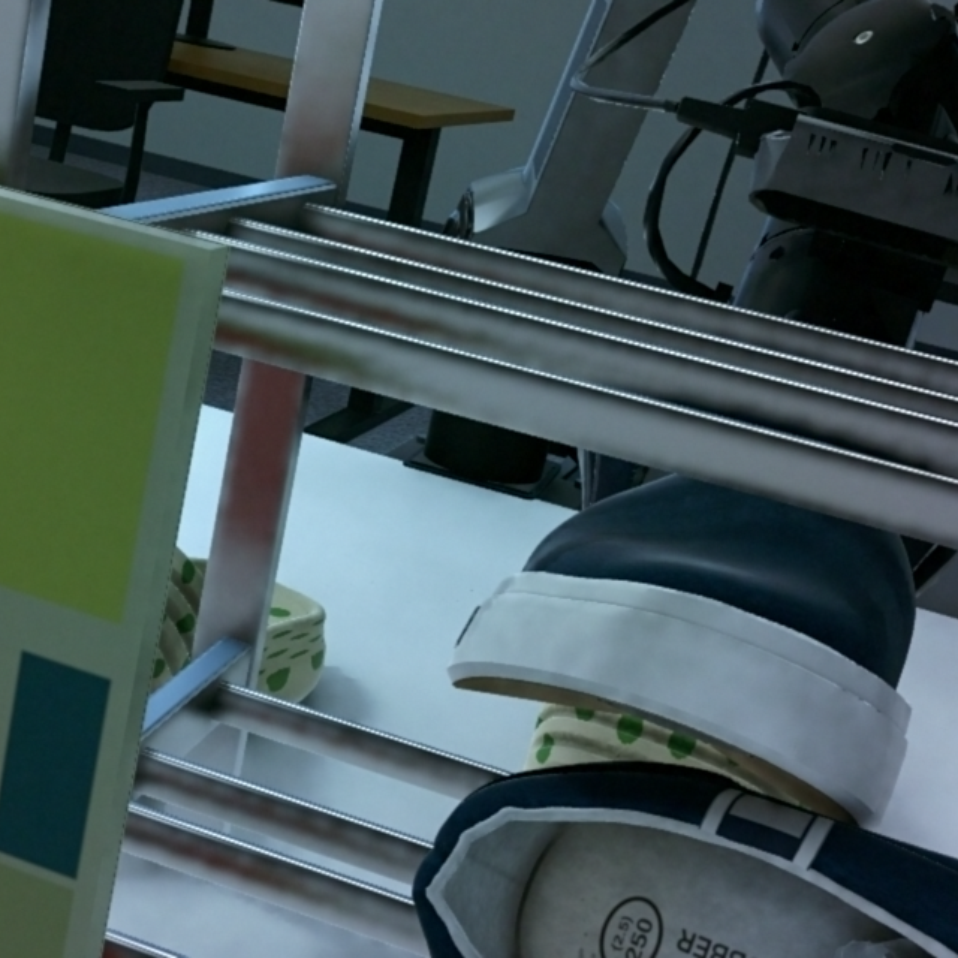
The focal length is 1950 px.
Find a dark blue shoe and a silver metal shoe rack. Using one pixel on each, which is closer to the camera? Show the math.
Dark blue shoe: pixel (684, 629), depth ~ 34.5 cm
Silver metal shoe rack: pixel (371, 318), depth ~ 42.4 cm
Compare the depths: 34.5 < 42.4
Answer: dark blue shoe
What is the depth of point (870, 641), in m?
0.369
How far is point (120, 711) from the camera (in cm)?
32.8
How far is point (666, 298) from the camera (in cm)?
49.6
